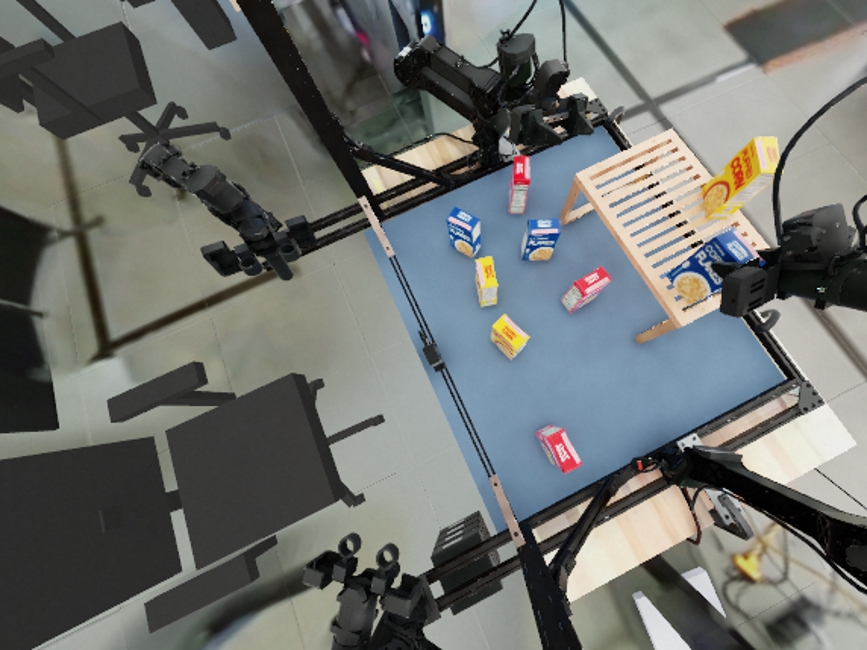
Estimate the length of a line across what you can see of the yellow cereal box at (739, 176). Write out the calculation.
Actual size ≈ 8.0 cm
Edge pixels: (728, 163), (756, 195)
Size in the image = √((756 - 728)² + (195 - 163)²) = 43 px
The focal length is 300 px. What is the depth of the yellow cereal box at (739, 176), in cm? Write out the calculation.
Depth = focal length × actual size / size in the image = 300 × 8.0 / 43 = 55.8 cm
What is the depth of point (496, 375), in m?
0.740
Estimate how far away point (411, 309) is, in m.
0.784
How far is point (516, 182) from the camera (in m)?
0.721
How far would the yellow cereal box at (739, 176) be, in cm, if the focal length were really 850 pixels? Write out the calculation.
Depth = focal length × actual size / size in the image = 850 × 8.0 / 43 = 158.1 cm
